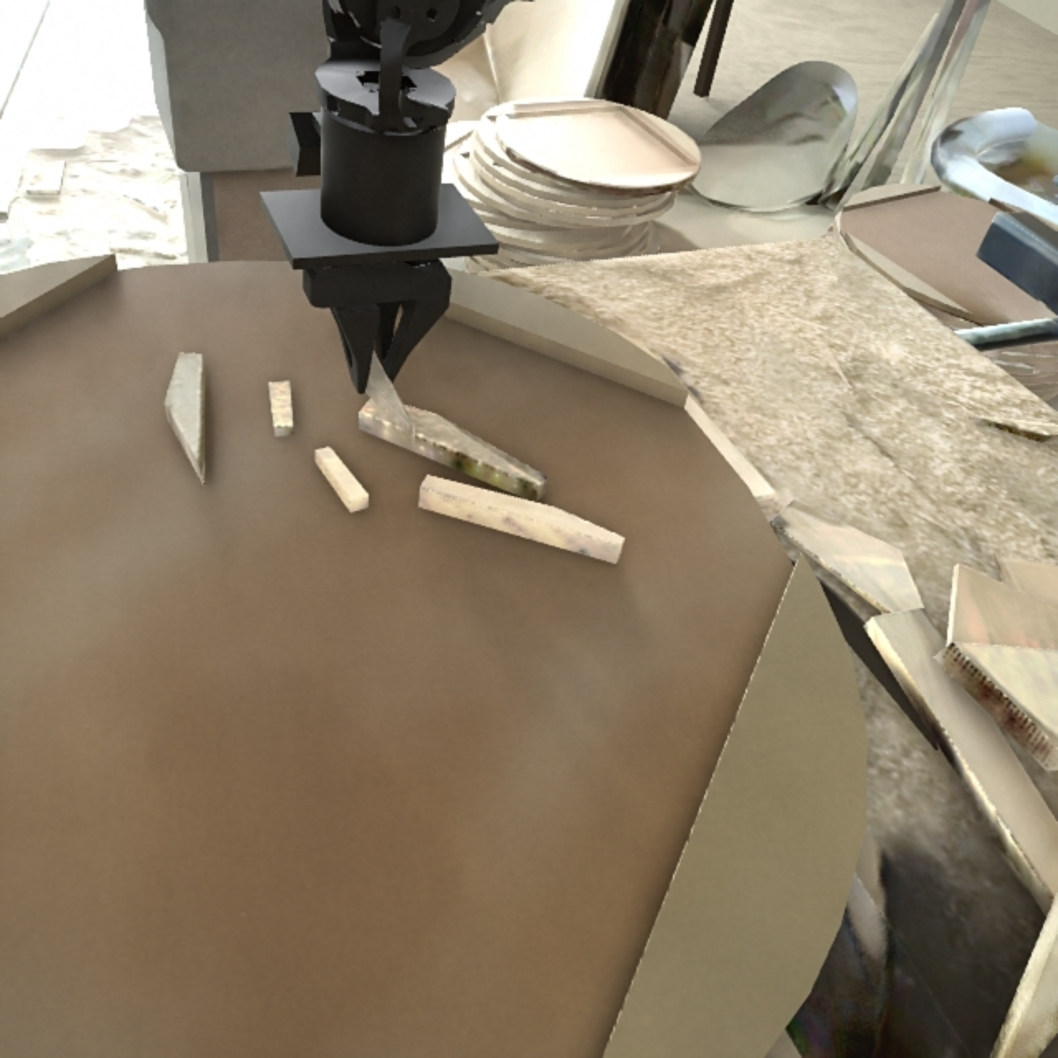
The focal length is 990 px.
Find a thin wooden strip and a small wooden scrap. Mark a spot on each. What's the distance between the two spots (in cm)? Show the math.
Thin wooden strip: at (478, 501), depth ≈ 54.1 cm
Small wooden scrap: at (285, 419), depth ≈ 58.3 cm
Offset across the image ≈ 12.6 cm
Depth offset = 58.3 - 54.1 = 4.2 cm
Distance = √(offset across the image² + depth offset²) = √(12.6² + 4.2²) = 13.3 cm
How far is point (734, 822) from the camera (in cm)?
42.4
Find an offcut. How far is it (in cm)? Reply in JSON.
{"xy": [817, 529], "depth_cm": 59.0}
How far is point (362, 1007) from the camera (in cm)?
36.4
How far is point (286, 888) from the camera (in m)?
0.392
